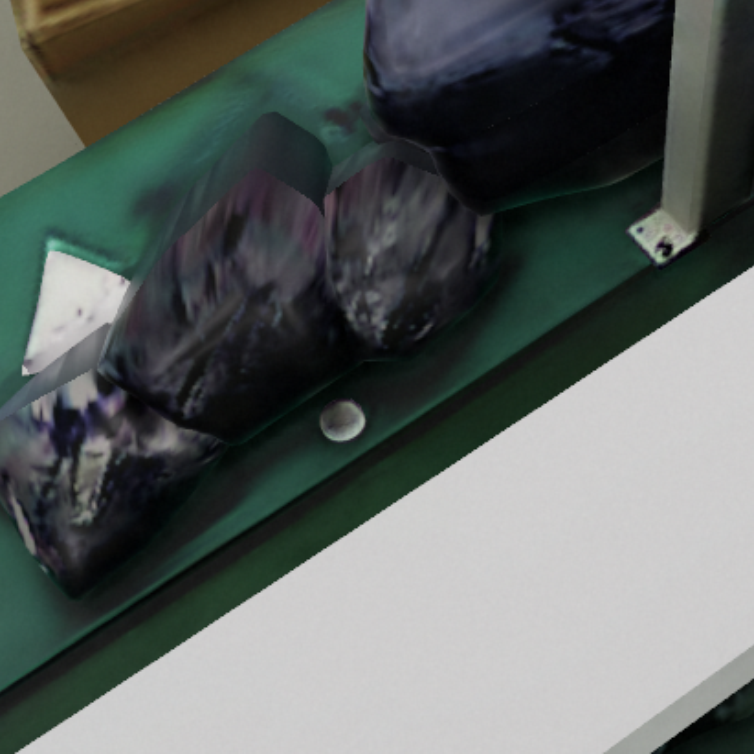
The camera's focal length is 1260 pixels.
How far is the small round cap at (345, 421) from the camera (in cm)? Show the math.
Actual size ≈ 3.4 cm
Edges: (319, 421), (364, 421)
Apparent size = 364 - 319 = 45 px
Depth = focal length × actual size / apparent size = 1260 × 3.4 / 45 = 95.2 cm
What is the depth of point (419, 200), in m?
0.939
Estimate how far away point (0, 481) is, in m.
0.885
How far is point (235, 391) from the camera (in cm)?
86.1
